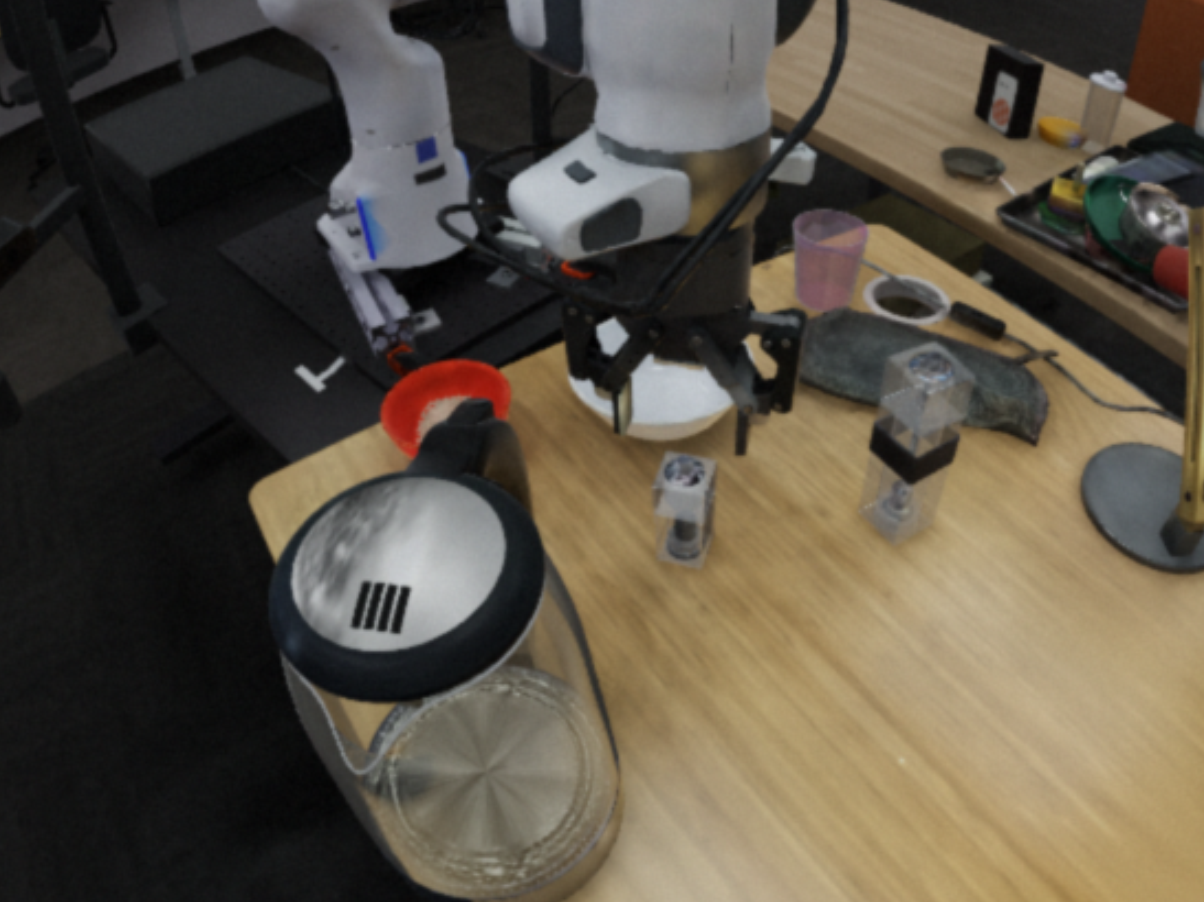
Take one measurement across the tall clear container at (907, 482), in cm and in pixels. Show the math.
Physical size ≈ 6.2 cm
Opposite edges: (871, 432), (954, 453)
Size in the image = √((954 − 871)² + (453 − 432)²) = 86 px
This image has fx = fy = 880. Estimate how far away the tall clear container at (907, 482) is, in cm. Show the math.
Depth = focal length × physical size / size in the image = 880 × 6.2 / 86 = 63.4 cm
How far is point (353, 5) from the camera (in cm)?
68.2
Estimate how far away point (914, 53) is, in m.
1.72
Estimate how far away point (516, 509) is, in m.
0.37
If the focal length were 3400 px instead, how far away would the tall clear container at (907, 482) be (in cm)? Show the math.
Depth = focal length × physical size / size in the image = 3400 × 6.2 / 86 = 245.1 cm
